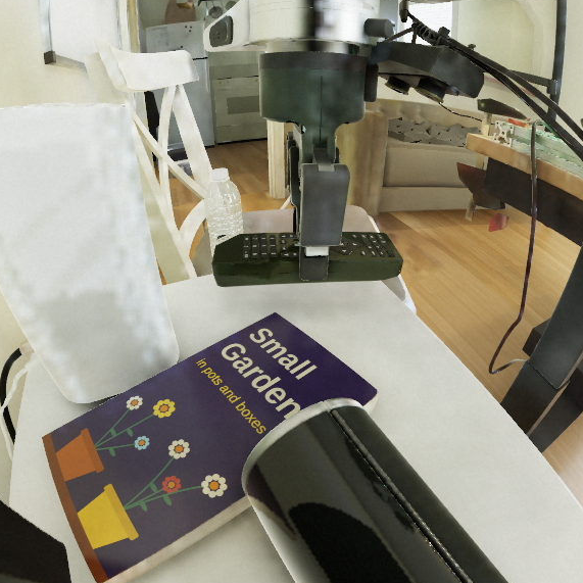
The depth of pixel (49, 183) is 133 millimeters.
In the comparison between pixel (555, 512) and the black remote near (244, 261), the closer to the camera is pixel (555, 512).
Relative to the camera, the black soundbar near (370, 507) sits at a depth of 94 millimeters.
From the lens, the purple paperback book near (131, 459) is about 156 millimeters away.
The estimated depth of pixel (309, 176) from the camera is 191 millimeters.
